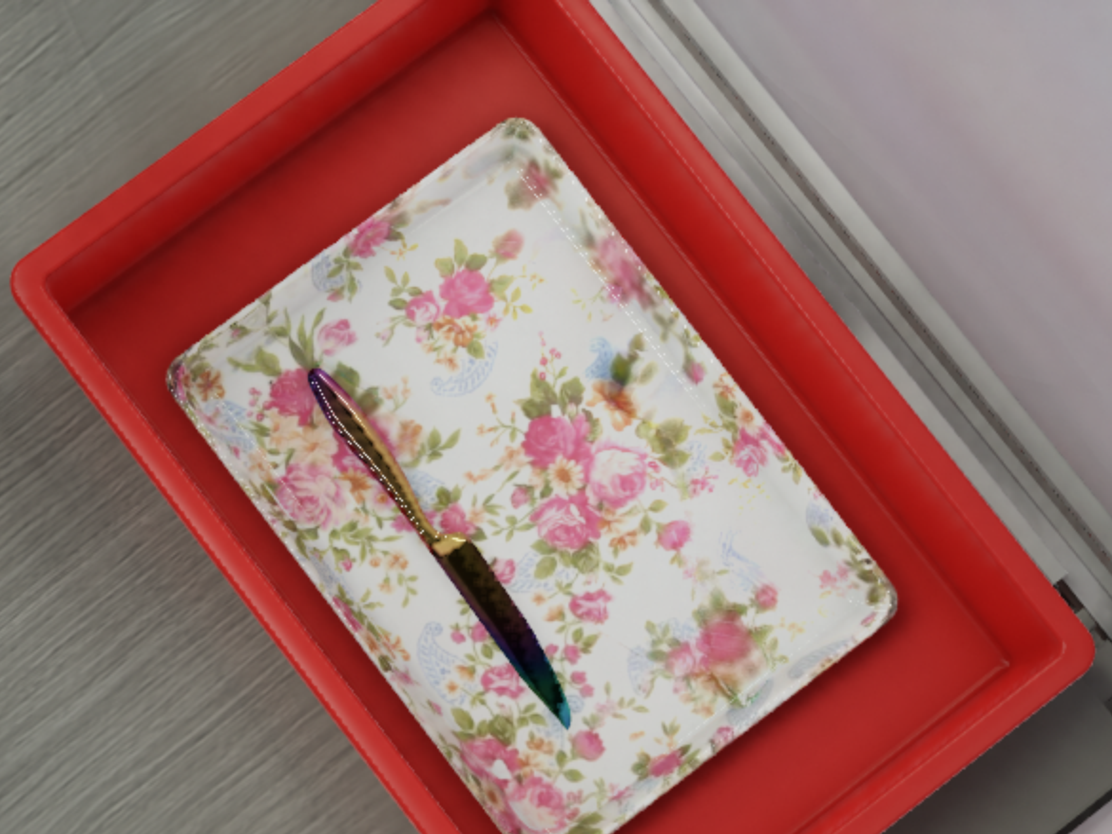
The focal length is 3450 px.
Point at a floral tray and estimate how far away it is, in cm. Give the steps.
Position in the image: (713, 511)
Edge pixels: (338, 239), (726, 746)
Size in pixels = sqrt((726 - 338)^2 + (746 - 239)^2) = 638 px
Actual size ≈ 29.7 cm
Distance = focal length * actual size / size in pixels = 3450 * 29.7 / 638 = 160.6 cm
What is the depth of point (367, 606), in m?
1.597
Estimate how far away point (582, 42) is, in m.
1.578
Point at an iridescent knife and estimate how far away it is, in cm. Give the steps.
Position in the image: (498, 625)
Edge pixels: (314, 368), (570, 707)
Size in pixels = sqrt((570 - 314)^2 + (707 - 368)^2) = 425 px
Actual size ≈ 19.7 cm
Distance = focal length * actual size / size in pixels = 3450 * 19.7 / 425 = 159.9 cm
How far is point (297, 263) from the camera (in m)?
1.627
